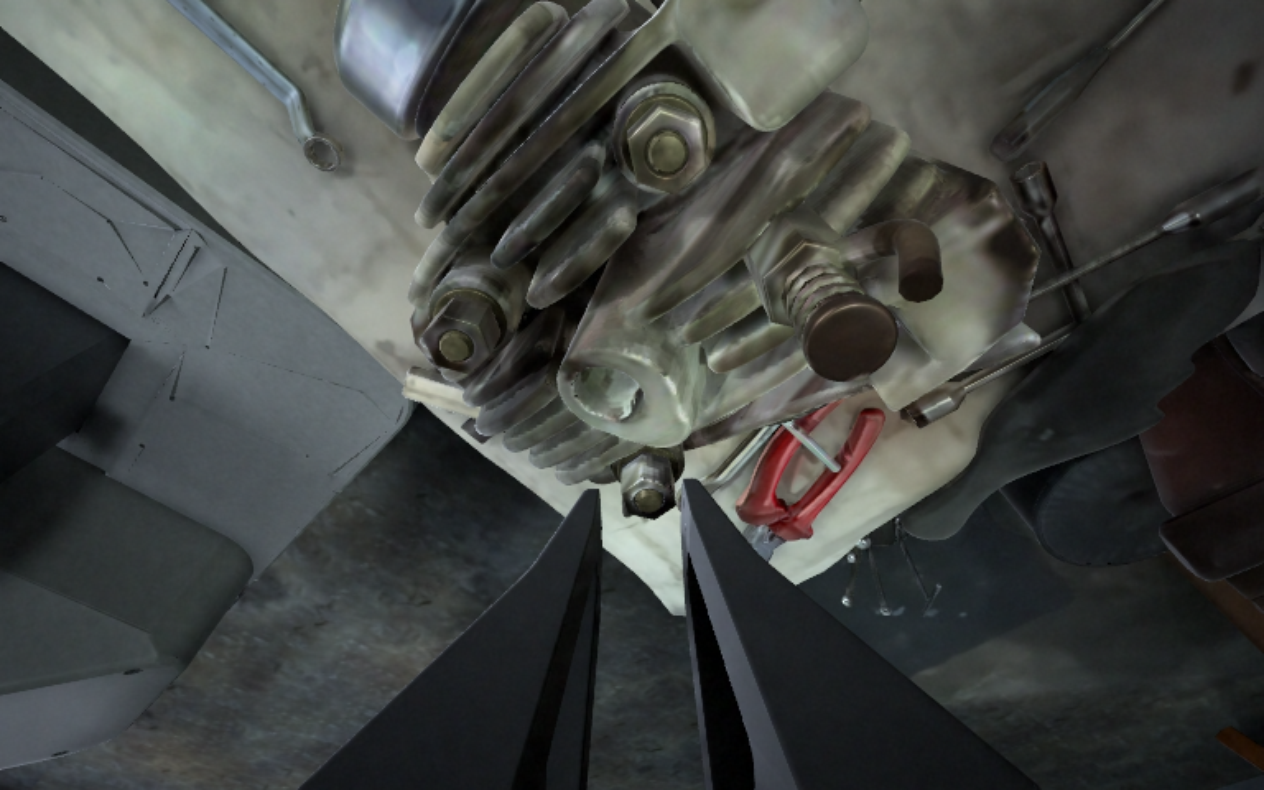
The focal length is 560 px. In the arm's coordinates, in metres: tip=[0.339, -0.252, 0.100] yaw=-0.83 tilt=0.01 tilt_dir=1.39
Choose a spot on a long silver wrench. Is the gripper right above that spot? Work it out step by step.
Long silver wrench: at (213, 20)
Spot straight below the gripper: (640, 476)
Offset right in the image ≈ -0.190 m
Offset up in the image ≈ 0.092 m
Image right, in the arm's axes = (cos(yaw), sin(yaw)) = (cos(-0.83), sin(-0.83)) = (0.675, -0.738)
Image up, in the arm's axes = (-sin(yaw), cos(yaw)) = (0.738, 0.675)
Move = offset right · image right + offset up · image up = -0.190 · (0.675, -0.738) + 0.092 · (0.738, 0.675) = (-0.060, 0.202) m
Target = tip + move = (0.339, -0.252) + (-0.060, 0.202) = (0.279, -0.050) m
Length of the move = √((-0.060)² + 0.202²) = 0.211 m
Lined up (within 0.02 m)? 0.211 ≥ 0.02, so no
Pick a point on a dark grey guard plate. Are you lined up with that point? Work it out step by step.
Dark grey guard plate: at (1050, 404)
Spot straight below the gripper: (640, 476)
Offset right in the image ≈ 0.250 m
Offset up in the image ≈ -0.105 m, after correcting for the viewing angle (in raw pixels, the point is above the landing spot)
Image right, in the arm's axes = (cos(yaw), sin(yaw)) = (cos(-0.83), sin(-0.83)) = (0.675, -0.738)
Image up, in the arm's axes = (-sin(yaw), cos(yaw)) = (0.738, 0.675)
Move = offset right · image right + offset up · image up = 0.250 · (0.675, -0.738) + (-0.105) · (0.738, 0.675) = (0.091, -0.255) m
Target = tip + move = (0.339, -0.252) + (0.091, -0.255) = (0.430, -0.507) m
Length of the move = √(0.091² + (-0.255)²) = 0.271 m
Lined up (within 0.02 m)? 0.271 ≥ 0.02, so no
